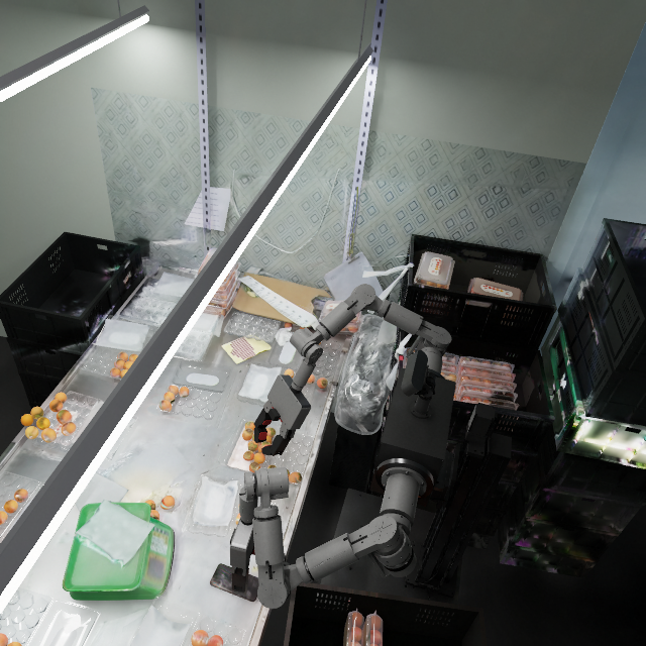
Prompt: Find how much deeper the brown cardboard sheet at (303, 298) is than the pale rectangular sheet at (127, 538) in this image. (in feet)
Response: 3.4

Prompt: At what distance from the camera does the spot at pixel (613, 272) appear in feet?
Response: 7.0

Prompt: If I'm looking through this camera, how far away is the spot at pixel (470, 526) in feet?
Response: 6.7

